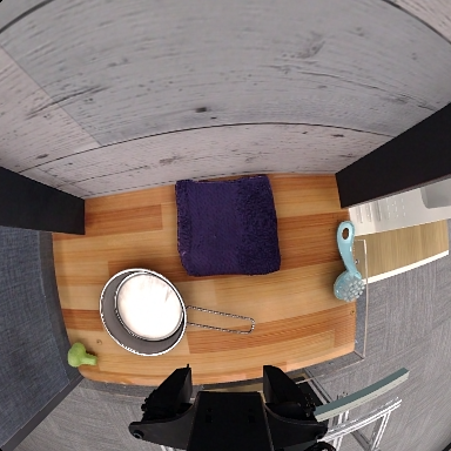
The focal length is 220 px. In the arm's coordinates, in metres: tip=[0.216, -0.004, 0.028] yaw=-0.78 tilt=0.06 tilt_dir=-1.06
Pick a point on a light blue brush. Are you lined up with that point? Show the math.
Light blue brush: at (348, 288)
Going straight down, the gripper lands at: (222, 329)
Gap right in the picture: about 0.142 m
Gap up in the picture: about 0.048 m
Picture right, in the arm's axes = (cos(yaw), sin(yaw)) = (cos(-0.78), sin(-0.78)) = (0.711, -0.703)
Picture up, in the arm's axes = (-sin(yaw), cos(yaw)) = (0.703, 0.711)
Move = gap right * picture right + gap up * picture up = 0.142 * (0.711, -0.703) + 0.048 * (0.703, 0.711) = (0.135, -0.066) m
Goal = tip + move = (0.216, -0.004) + (0.135, -0.066) = (0.351, -0.070) m
Length of the move = sqrt(0.135^2 + (-0.066)^2) = 0.150 m
Lined up (within 0.02 m)? 0.150 >= 0.02, so no
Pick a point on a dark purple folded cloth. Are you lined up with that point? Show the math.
Dark purple folded cloth: at (209, 235)
Going straight down, the gripper lands at: (222, 329)
Gap right in the picture: about -0.014 m
Gap up in the picture: about 0.110 m
Picture right, in the arm's axes = (cos(yaw), sin(yaw)) = (cos(-0.78), sin(-0.78)) = (0.711, -0.703)
Picture up, in the arm's axes = (-sin(yaw), cos(yaw)) = (0.703, 0.711)
Move = gap right * picture right + gap up * picture up = -0.014 * (0.711, -0.703) + 0.110 * (0.703, 0.711) = (0.067, 0.088) m
Goal = tip + move = (0.216, -0.004) + (0.067, 0.088) = (0.283, 0.084) m
Length of the move = sqrt(0.067^2 + 0.088^2) = 0.111 m
Lined up (within 0.02 m)? 0.111 >= 0.02, so no
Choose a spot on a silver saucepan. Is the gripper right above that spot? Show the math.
Silver saucepan: at (129, 312)
Going straight down, the gripper lands at: (222, 329)
Gap right in the picture: about -0.111 m
Gap up in the picture: about 0.017 m
Picture right, in the arm's axes = (cos(yaw), sin(yaw)) = (cos(-0.78), sin(-0.78)) = (0.711, -0.703)
Picture up, in the arm's axes = (-sin(yaw), cos(yaw)) = (0.703, 0.711)
Move = gap right * picture right + gap up * picture up = -0.111 * (0.711, -0.703) + 0.017 * (0.703, 0.711) = (-0.067, 0.090) m
Goal = tip + move = (0.216, -0.004) + (-0.067, 0.090) = (0.149, 0.086) m
Length of the move = sqrt((-0.067)^2 + 0.090^2) = 0.112 m
Lined up (within 0.02 m)? 0.112 >= 0.02, so no
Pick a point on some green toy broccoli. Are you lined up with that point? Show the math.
Green toy broccoli: at (75, 357)
Going straight down, the gripper lands at: (222, 329)
Gap right in the picture: about -0.188 m
Gap up in the picture: about -0.050 m
Picture right, in the arm's axes = (cos(yaw), sin(yaw)) = (cos(-0.78), sin(-0.78)) = (0.711, -0.703)
Picture up, in the arm's axes = (-sin(yaw), cos(yaw)) = (0.703, 0.711)
Move = gap right * picture right + gap up * picture up = -0.188 * (0.711, -0.703) + (-0.050) * (0.703, 0.711) = (-0.169, 0.097) m
Goal = tip + move = (0.216, -0.004) + (-0.169, 0.097) = (0.047, 0.093) m
Length of the move = sqrt((-0.169)^2 + 0.097^2) = 0.195 m
Lined up (within 0.02 m)? 0.195 >= 0.02, so no
